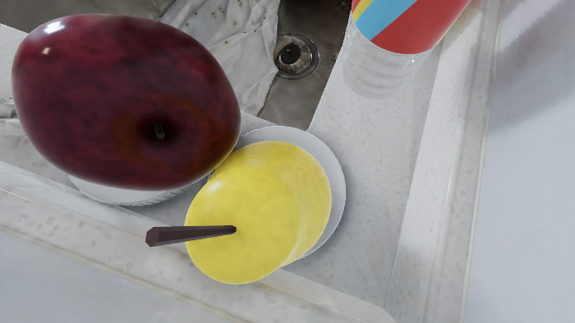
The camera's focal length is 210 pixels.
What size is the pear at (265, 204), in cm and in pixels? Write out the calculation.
Actual span ≈ 6.4 cm
Edge pixels: (198, 268), (315, 159)
Span in pixels = sqrt((315 - 198)^2 + (268 - 159)^2) = 160 px
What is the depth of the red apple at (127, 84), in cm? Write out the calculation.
Actual span ≈ 6.3 cm
Edge pixels: (116, 188), (135, 16)
Span in pixels = sqrt((135 - 116)^2 + (188 - 16)^2) = 173 px
Depth = focal length * actual span / span in pixels = 210 * 6.3 / 173 = 7.6 cm
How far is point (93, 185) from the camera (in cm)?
12.5
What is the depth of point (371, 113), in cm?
16.7
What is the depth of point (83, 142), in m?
0.07
